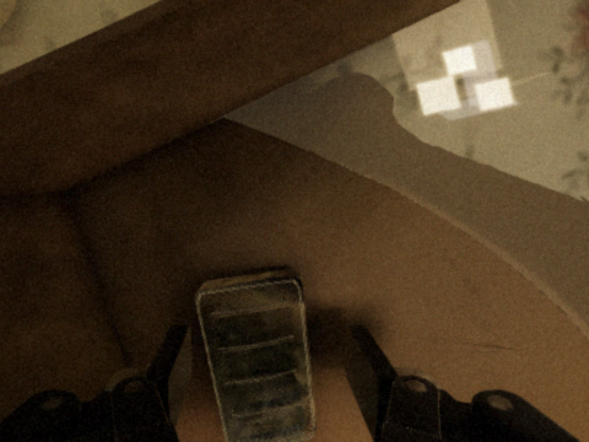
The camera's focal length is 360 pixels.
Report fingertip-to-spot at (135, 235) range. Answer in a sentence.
Measured at the fingertips, my distance to the spot at (135, 235) is 74 mm.

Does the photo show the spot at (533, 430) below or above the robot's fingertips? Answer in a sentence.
In the photo, the spot at (533, 430) is below the robot's fingertips.

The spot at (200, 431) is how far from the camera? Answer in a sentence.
The spot at (200, 431) lies at roughly 176 mm from the camera.

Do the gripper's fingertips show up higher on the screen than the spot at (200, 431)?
Yes.

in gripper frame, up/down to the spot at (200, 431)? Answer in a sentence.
Measured in the wrist cam image, the spot at (200, 431)'s vertical distance from the end effector's aim line is 59 mm down.

